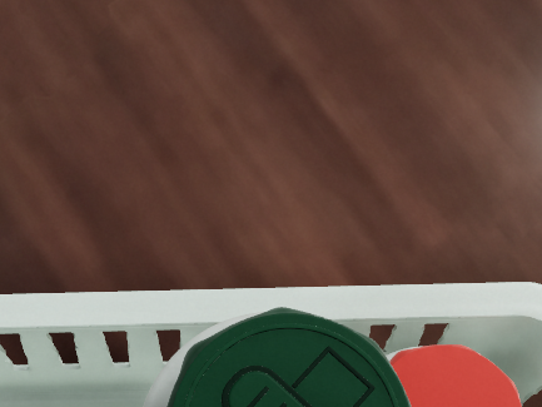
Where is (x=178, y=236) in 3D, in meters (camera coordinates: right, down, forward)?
(-0.028, 0.010, 0.383)

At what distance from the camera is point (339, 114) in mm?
399

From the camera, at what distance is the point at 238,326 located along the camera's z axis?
7.22 inches

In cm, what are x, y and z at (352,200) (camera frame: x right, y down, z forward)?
(2.4, -0.1, 39.0)

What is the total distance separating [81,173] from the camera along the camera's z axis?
1.276ft

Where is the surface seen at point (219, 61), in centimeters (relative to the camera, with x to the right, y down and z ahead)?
(-1.6, -4.4, 40.4)

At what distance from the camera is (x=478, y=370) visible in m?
0.290

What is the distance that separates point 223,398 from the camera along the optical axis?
0.180 meters

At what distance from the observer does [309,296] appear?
12.62 inches

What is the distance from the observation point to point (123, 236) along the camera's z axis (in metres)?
0.383

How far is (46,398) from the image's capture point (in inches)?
14.21

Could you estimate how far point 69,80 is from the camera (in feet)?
1.310
